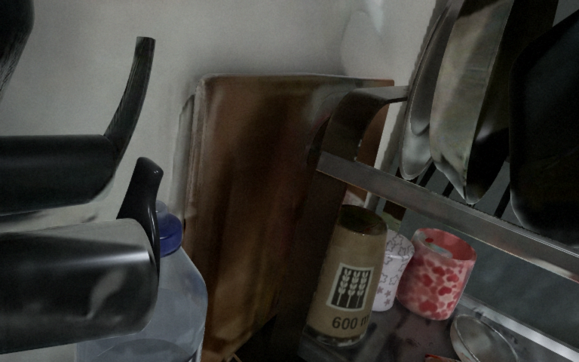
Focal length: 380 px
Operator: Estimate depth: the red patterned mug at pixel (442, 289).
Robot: 17.9 inches.
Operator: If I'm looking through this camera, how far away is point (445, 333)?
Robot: 17.9 inches.
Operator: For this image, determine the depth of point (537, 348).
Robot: 18.4 inches.
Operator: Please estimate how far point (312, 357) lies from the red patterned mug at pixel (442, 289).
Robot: 7.1 inches.
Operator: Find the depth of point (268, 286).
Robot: 16.4 inches.
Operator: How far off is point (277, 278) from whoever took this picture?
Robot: 16.9 inches.
